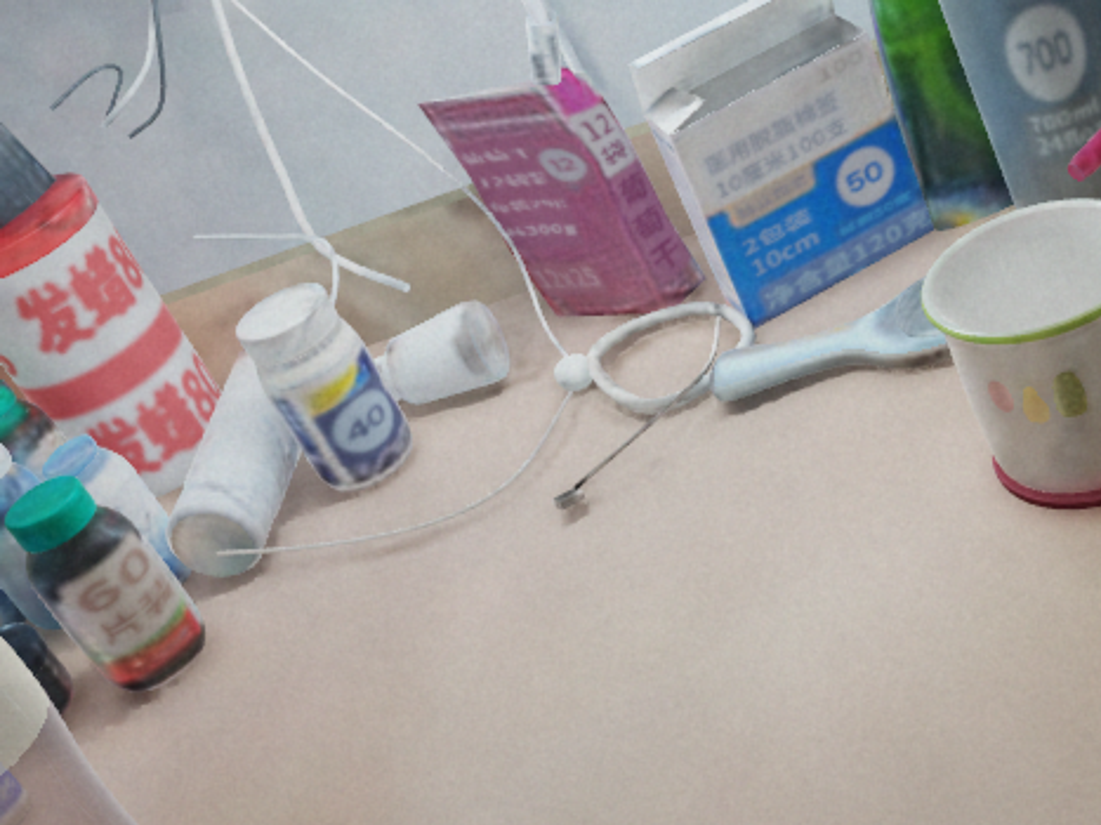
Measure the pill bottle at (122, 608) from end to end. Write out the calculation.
True size ≈ 9.0 cm
Edge pixels: (70, 538), (174, 676)
Size in the image = √((174 - 70)² + (676 - 538)²) = 173 px
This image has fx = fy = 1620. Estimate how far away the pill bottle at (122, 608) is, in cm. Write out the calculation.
Distance = focal length · true size / size in the image = 1620 · 9.0 / 173 = 84.3 cm
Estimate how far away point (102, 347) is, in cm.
93.4
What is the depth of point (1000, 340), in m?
0.635
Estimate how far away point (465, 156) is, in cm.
92.1
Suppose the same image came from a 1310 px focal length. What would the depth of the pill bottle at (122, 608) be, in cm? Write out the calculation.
Distance = focal length · true size / size in the image = 1310 · 9.0 / 173 = 68.2 cm
